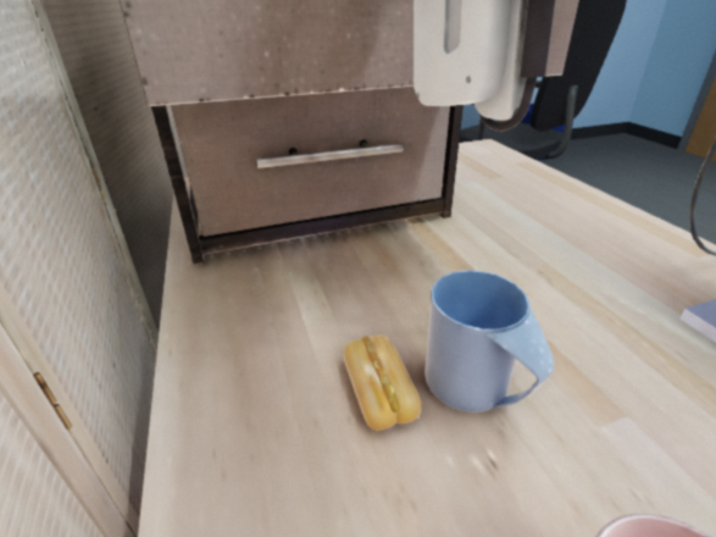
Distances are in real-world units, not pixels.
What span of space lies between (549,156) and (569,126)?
0.169 metres

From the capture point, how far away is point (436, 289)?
361 millimetres

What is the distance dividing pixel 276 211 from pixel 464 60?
417mm

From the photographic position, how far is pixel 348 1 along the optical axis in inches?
11.37

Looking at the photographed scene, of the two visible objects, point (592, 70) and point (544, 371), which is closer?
point (544, 371)

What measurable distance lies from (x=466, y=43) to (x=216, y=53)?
0.181 meters

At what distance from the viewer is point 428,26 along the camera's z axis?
0.217 meters

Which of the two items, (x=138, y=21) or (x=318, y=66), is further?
(x=318, y=66)

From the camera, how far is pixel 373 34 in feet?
1.005

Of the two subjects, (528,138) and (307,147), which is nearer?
(307,147)

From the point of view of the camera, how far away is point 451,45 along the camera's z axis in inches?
8.06

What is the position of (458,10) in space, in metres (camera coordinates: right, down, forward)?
(0.049, -0.126, 0.194)

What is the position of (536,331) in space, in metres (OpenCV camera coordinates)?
(0.138, 0.048, 0.319)

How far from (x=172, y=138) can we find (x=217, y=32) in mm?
241

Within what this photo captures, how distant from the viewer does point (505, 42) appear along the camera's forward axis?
18.1 centimetres

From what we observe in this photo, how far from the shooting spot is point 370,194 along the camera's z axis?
0.609m

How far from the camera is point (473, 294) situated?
0.387 m
